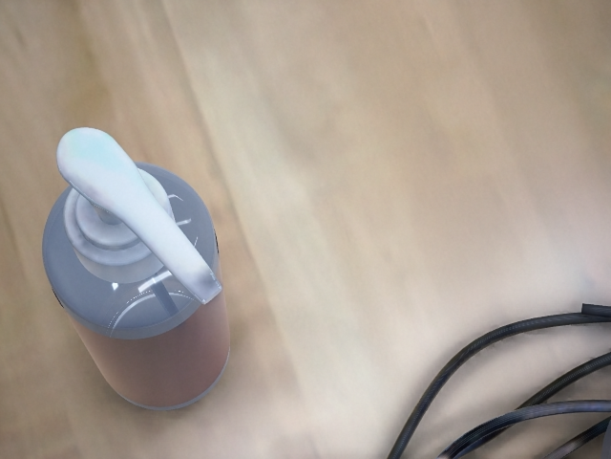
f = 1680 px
Q1. From this vantage point, how far off is point [571, 256]?
A1. Around 59.9 centimetres

Q2. Is point [36, 358] less than 100 centimetres from the camera?
A2. Yep

Q3. What's the camera's distance to point [470, 2]?
A3. Around 62.3 centimetres

Q4. Looking at this photo, what's the depth of point [272, 404]?
A4. Around 58.4 centimetres

Q5. How far does point [42, 203] lie from the point of view of this shot?
A5. Around 60.1 centimetres

